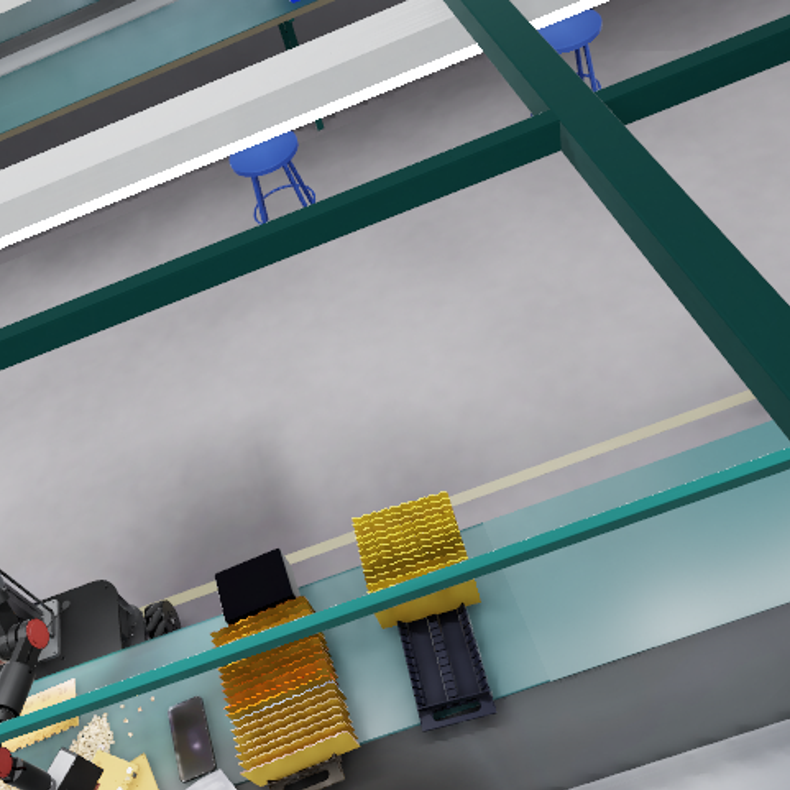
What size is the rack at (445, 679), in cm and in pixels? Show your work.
Real size ≈ 21.9 cm
Edges: (432, 614), (460, 722)
Size in the image = √((460 − 432)² + (722 − 614)²) = 112 px
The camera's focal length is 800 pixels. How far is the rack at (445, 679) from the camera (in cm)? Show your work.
Depth = focal length × real size ÷ size in the image = 800 × 21.9 ÷ 112 = 156.4 cm
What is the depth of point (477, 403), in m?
2.857
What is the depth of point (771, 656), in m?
1.405
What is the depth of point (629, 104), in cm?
63.1
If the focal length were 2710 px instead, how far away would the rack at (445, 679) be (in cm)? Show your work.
Depth = focal length × real size ÷ size in the image = 2710 × 21.9 ÷ 112 = 529.9 cm
